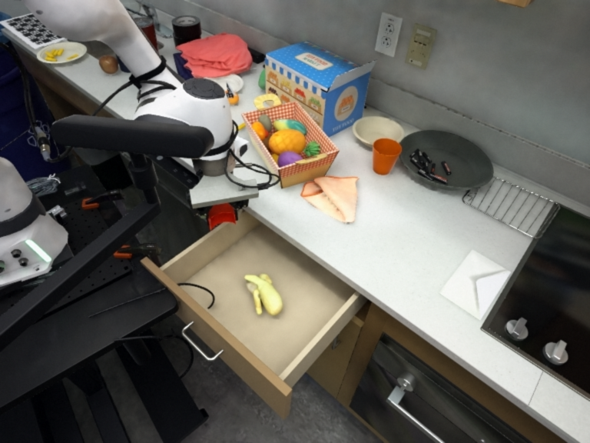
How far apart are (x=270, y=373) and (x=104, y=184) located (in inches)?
72.32

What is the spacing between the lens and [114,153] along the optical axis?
2056mm

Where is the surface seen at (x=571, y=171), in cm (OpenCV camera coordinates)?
(73.5, -13.2, 100.2)

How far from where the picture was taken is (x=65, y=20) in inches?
20.11

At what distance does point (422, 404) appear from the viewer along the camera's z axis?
36.58 inches

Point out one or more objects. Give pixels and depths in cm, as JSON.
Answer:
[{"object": "dark grey round tray", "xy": [455, 148], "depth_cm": 116.1}, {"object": "orange cup", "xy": [382, 150], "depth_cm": 108.9}, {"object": "black tape roll", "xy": [183, 28], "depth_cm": 149.0}, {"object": "pink cloth", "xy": [213, 53], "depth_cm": 143.1}, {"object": "peach cloth", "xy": [333, 204], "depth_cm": 99.0}]

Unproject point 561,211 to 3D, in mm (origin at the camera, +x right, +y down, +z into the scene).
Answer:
(709, -28, 1003)

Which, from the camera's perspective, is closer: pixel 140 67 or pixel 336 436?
pixel 140 67

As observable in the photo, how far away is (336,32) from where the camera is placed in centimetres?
126.2

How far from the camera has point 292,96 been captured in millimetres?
1184

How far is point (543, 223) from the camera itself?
972 mm

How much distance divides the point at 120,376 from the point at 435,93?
5.180ft

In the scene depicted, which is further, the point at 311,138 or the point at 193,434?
the point at 193,434

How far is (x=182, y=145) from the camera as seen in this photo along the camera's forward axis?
0.406 meters

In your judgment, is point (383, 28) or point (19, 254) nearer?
point (19, 254)

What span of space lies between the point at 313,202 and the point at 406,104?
507mm

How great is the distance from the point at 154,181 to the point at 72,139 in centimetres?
9.5

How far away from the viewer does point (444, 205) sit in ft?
3.312
